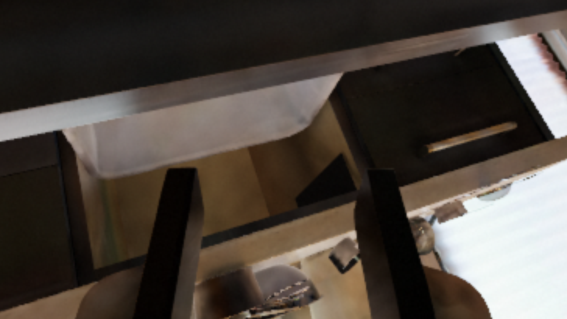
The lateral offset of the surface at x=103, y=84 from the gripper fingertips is 2.1 inches to the left.
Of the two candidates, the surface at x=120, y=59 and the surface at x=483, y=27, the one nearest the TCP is the surface at x=120, y=59.
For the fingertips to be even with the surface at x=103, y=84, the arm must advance 1.3 inches.
